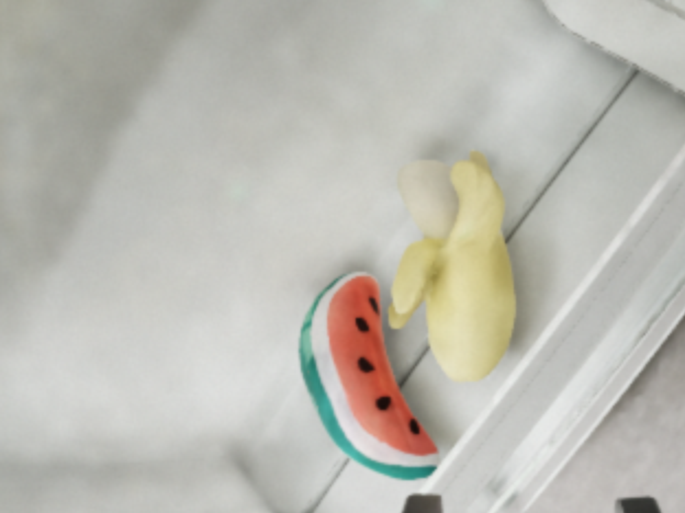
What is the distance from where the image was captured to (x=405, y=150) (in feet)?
1.202

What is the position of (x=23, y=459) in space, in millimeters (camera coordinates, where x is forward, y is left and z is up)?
(295, 181, -100)

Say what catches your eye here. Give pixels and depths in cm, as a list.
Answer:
- yellow banana toy (479,305): 30.3 cm

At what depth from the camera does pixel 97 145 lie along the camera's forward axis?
0.789ft

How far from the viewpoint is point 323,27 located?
0.276 meters

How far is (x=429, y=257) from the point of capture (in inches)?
12.06

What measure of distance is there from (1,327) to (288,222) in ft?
0.532

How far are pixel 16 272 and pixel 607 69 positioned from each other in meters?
0.331

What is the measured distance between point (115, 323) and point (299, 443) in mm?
165

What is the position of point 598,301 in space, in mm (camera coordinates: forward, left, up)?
(255, -113, -19)

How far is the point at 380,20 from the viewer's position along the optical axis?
293 mm

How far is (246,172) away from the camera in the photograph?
301 millimetres

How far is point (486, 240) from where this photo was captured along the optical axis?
30.6 centimetres

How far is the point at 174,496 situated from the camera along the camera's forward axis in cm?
36.1

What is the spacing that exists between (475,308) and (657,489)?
61.8 centimetres
